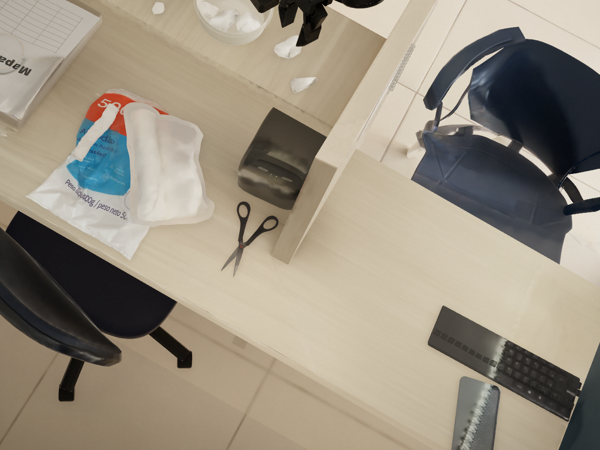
distance from camera to the white cotton strip located at (108, 120)? Tell me briefly.

Somewhere near 187 cm.

Can you see whether the mobile phone located at (483, 399) or the navy armchair located at (551, 103) is farther from the camera? Answer in a sentence.

The navy armchair is more distant.

Which is at a greater distance from the camera, the white cotton wool roll located at (155, 191) or the spot at (68, 390)? Tell me briefly.

The spot at (68, 390), I'd say.

Guess how far the keyboard located at (449, 336) is from the lens. Answer in a sentence.

The keyboard located at (449, 336) sits about 185 cm away.

I'd like the distance from the camera to the black handled scissors located at (243, 221). Tell me briefly.

Close to 187 cm.

How far away from the viewer does the spot at (438, 172) sit? Tell me briefly.

About 236 cm.

Estimate how far from the lens the spot at (41, 342) is. Answer in a sentence.

Its depth is about 159 cm.

In three-dimensional space, how far apart are the white cotton wool roll located at (155, 191) and the spot at (68, 390)? Tell me briefly.

Around 81 cm, point to point.

